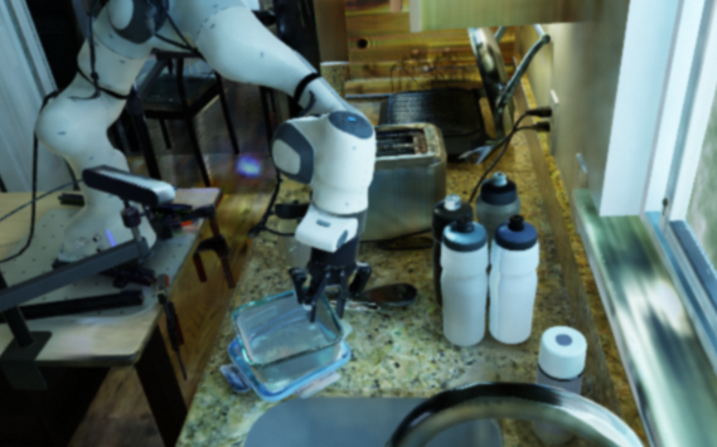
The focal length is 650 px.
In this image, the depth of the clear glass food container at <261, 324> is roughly 114 centimetres.
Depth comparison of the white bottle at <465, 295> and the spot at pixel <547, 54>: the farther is the spot at pixel <547, 54>.
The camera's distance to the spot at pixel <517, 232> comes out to 99 centimetres.
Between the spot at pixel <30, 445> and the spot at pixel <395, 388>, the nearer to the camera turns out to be the spot at pixel <395, 388>.
